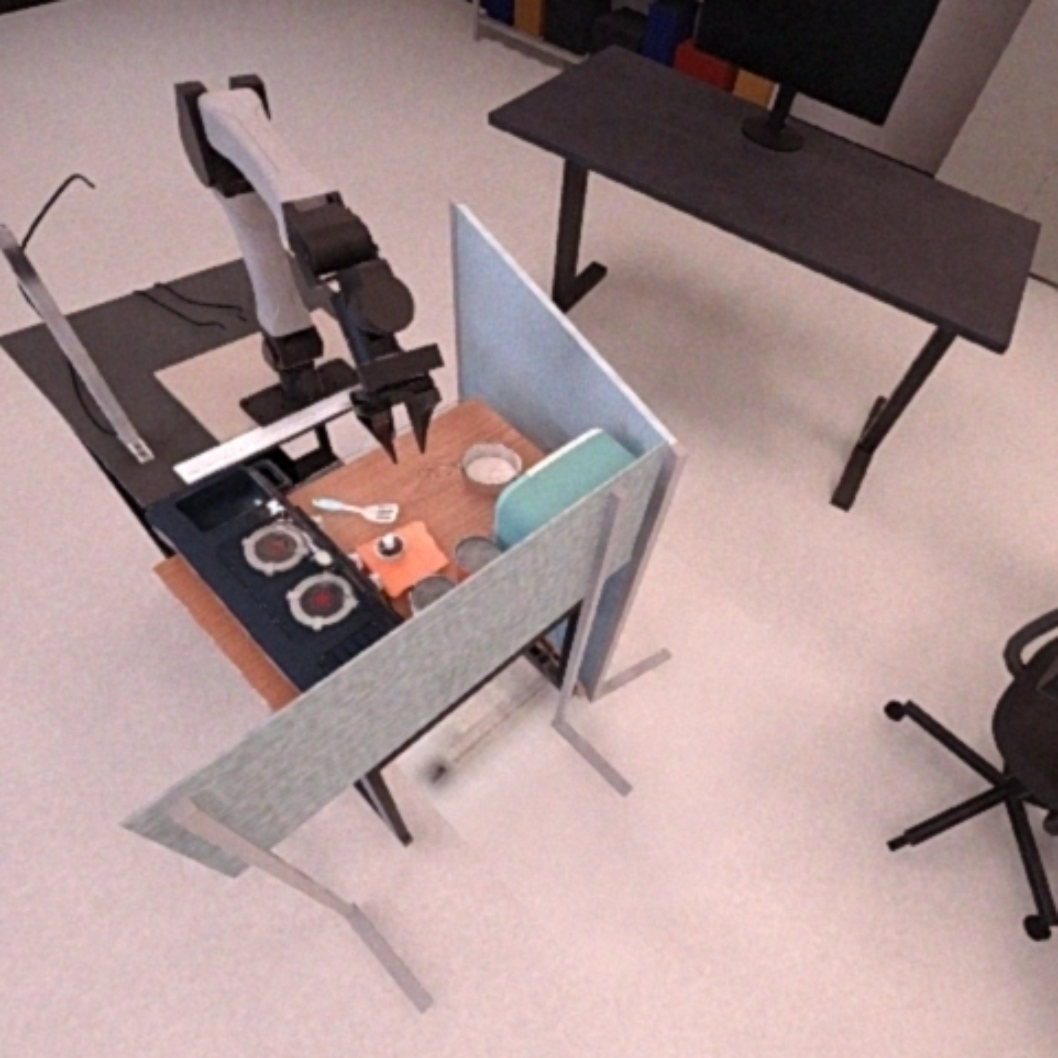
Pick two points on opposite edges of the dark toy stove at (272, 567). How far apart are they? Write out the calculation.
Actual size ≈ 18.2 cm
Opposite edges: (226, 609), (322, 524)
Size in the image = √((322 - 226)² + (609 - 524)²) = 128 px
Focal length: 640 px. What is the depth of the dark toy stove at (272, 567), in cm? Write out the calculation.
Distance from the camera = focal length · actual size / size in the image = 640 · 18.2 / 128 = 91.0 cm
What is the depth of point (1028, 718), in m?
1.299
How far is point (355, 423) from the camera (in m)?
2.047
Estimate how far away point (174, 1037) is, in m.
1.195
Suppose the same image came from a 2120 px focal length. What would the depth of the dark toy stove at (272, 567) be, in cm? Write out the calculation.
Distance from the camera = focal length · actual size / size in the image = 2120 · 18.2 / 128 = 301.4 cm
